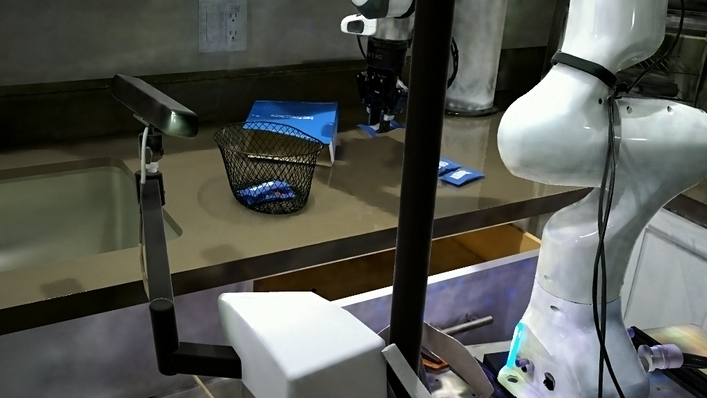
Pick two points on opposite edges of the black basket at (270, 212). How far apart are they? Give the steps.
True size ≈ 15.8 cm
Edge pixels: (220, 152), (312, 180)
Apparent size = √((312 - 220)² + (180 - 152)²) = 96 px
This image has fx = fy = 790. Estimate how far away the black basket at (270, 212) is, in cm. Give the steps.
Depth = focal length · true size / apparent size = 790 · 15.8 / 96 = 130.0 cm
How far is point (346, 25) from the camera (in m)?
1.418
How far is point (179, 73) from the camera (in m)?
1.682
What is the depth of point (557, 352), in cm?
97.4
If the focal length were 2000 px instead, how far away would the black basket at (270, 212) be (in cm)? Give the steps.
Depth = focal length · true size / apparent size = 2000 · 15.8 / 96 = 329.2 cm
